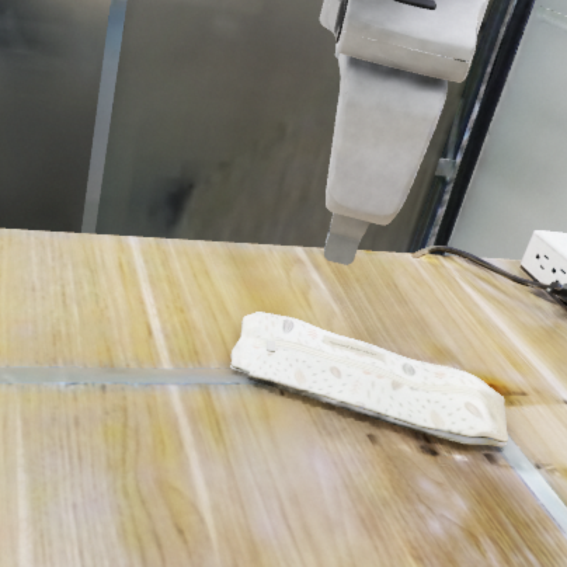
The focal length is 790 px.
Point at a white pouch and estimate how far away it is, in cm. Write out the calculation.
Location: (390, 395)
Opposite edges: (240, 339), (506, 422)
Size in pixels = √((506 - 240)² + (422 - 339)²) = 279 px
Real size ≈ 21.4 cm
Depth = focal length × real size / size in pixels = 790 × 21.4 / 279 = 60.6 cm
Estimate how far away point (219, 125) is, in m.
2.028
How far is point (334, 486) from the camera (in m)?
0.519
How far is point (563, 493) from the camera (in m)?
0.561
